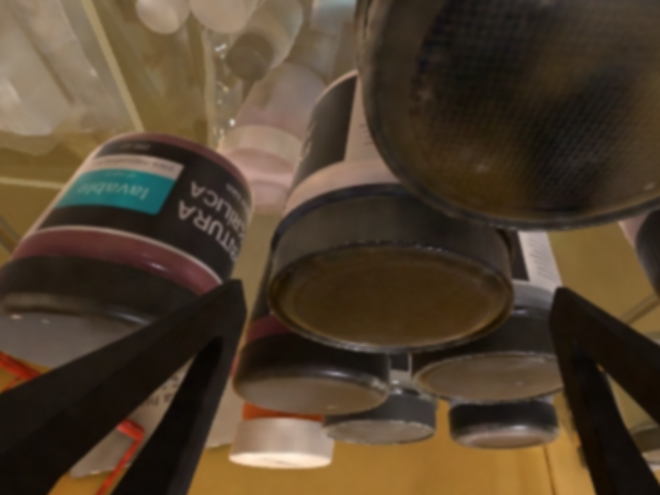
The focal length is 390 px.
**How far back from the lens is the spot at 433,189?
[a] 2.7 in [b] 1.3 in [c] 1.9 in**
[a] 2.7 in

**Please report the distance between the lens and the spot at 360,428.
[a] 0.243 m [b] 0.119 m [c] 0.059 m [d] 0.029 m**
[a] 0.243 m

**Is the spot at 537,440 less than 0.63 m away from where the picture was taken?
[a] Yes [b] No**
[a] Yes

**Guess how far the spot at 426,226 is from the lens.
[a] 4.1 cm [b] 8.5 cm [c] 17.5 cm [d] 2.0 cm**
[b] 8.5 cm

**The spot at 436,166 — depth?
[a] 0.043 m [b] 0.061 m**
[b] 0.061 m

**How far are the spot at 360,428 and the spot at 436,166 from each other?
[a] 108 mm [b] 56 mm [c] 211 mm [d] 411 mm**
[c] 211 mm

